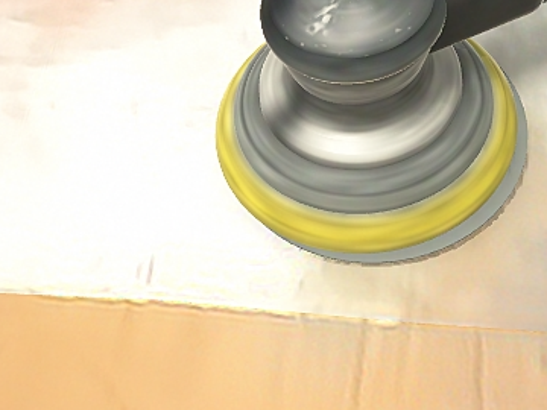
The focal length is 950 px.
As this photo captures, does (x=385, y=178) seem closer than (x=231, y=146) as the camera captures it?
Yes

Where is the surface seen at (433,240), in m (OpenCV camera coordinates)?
(0.056, 0.012, 0.336)

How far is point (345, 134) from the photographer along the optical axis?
32.7cm

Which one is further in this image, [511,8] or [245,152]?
[245,152]

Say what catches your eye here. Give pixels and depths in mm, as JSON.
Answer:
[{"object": "grey orbital sander", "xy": [341, 158], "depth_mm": 326}]

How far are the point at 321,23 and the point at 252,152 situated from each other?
6.5cm

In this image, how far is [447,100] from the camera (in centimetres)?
33.1

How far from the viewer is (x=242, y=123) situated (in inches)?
13.87

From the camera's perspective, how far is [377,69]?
0.295 metres

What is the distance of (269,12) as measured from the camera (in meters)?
0.309

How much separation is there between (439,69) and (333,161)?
0.052m

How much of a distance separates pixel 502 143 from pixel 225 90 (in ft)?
0.363

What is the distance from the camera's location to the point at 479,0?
1.019 ft

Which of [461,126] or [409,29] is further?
[461,126]

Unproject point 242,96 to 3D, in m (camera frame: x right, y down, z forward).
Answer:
(-0.012, -0.041, 0.359)

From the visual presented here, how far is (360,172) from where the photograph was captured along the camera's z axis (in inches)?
12.95

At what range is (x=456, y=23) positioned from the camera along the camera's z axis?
1.035 feet

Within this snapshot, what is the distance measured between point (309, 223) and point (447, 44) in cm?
7.8
